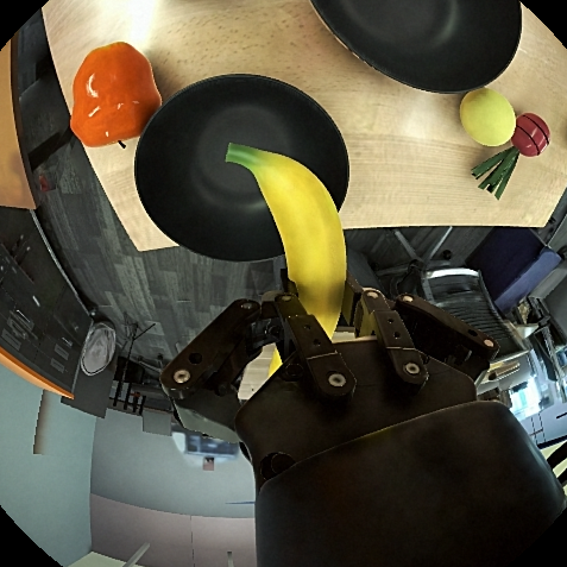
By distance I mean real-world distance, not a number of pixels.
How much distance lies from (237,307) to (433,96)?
25.7cm

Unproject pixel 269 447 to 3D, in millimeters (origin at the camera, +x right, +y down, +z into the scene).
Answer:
(-4, 41, 53)

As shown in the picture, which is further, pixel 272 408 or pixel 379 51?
pixel 379 51

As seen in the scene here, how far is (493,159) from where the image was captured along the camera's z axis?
190 millimetres

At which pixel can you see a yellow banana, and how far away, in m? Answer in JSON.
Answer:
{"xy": [314, 266], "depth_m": 0.128}

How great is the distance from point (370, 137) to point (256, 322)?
0.21 metres

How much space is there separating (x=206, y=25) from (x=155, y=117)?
0.10 metres

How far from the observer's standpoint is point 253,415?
2.46 inches

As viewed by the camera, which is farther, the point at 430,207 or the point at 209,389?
the point at 430,207

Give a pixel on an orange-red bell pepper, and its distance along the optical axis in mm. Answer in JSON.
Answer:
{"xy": [120, 71], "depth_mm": 100}

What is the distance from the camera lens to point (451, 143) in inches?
7.87

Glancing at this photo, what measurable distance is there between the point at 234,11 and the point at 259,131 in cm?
11.6

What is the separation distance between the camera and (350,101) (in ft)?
0.58

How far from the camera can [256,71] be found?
155 millimetres

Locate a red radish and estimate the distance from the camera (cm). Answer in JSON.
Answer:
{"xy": [534, 144], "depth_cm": 13.9}

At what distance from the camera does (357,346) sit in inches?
3.52

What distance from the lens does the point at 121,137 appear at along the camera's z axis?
0.437 feet

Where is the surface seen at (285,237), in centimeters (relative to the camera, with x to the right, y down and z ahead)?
(0.1, -2.4, 12.9)

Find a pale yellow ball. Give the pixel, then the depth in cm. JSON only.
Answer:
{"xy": [479, 115], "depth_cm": 13.5}

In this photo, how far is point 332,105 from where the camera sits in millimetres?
181
